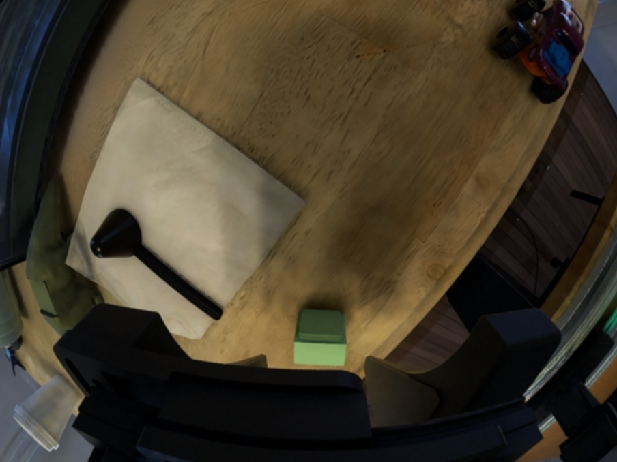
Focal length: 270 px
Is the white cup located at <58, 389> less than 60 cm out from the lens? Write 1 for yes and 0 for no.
1
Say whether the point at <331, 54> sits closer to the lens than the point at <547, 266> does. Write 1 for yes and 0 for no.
1
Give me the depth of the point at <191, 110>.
It's 14.4 cm away.
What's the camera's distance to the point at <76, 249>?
Around 16.6 cm.
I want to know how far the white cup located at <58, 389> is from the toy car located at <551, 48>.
approx 64.5 cm
